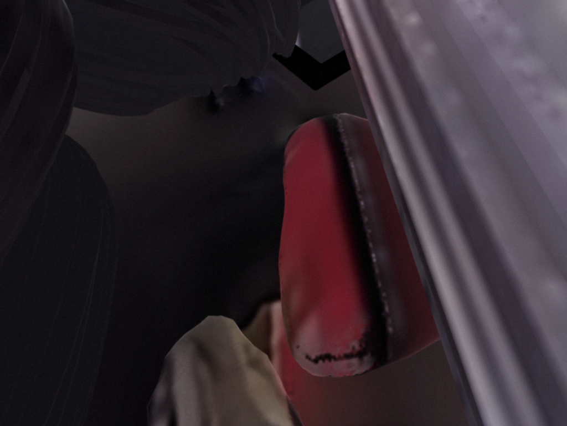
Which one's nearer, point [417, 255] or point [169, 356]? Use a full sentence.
Of point [417, 255] and point [169, 356], nearest the camera position is point [417, 255].

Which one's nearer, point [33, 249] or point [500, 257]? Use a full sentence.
Of point [33, 249] and point [500, 257], nearest the camera position is point [500, 257].

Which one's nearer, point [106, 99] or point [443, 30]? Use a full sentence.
Of point [106, 99] and point [443, 30], nearest the camera position is point [443, 30].

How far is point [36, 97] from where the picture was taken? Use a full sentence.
Point [36, 97] appears at a camera distance of 3.7 inches.

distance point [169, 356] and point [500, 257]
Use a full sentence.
A straight line from point [169, 356] to point [500, 257] would be 4.9 inches long.

